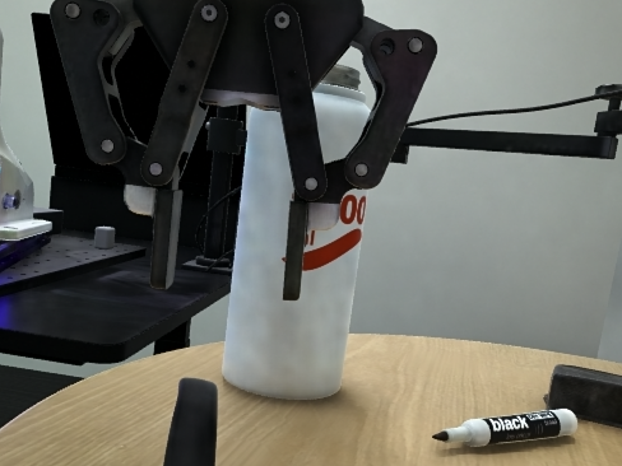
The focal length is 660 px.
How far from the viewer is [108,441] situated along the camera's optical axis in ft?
1.148

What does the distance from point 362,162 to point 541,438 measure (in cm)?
28.2

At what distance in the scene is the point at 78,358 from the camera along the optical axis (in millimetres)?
492

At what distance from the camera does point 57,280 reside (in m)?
0.712

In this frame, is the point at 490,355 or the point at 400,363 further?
the point at 490,355

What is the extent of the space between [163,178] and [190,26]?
0.054 metres

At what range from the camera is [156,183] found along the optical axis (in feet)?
0.798

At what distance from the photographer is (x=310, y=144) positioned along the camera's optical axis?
244mm

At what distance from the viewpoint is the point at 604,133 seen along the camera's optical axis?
2.253ft

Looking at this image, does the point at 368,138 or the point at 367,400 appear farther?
the point at 367,400

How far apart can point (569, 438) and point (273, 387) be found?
205 millimetres

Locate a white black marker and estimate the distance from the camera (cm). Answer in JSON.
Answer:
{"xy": [476, 433], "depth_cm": 40.3}

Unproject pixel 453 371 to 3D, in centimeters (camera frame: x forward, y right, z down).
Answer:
(58.8, 12.6, 12.3)

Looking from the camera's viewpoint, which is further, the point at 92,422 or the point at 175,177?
the point at 92,422

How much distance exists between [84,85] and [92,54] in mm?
11

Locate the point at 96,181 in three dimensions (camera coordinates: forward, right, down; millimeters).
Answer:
(1175, -381, -91)

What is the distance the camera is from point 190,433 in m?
0.221

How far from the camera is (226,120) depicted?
90.3 cm
